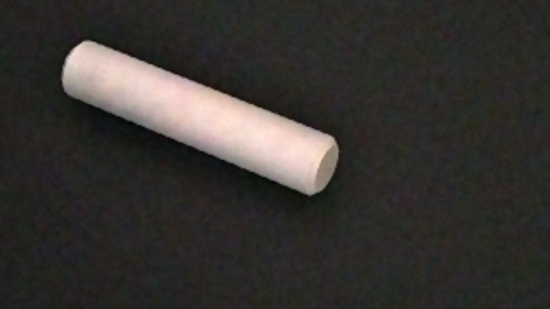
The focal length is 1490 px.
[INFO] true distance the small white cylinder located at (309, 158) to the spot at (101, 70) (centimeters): 3.9
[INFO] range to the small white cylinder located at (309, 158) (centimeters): 23.1
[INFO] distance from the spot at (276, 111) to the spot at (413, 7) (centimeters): 2.8
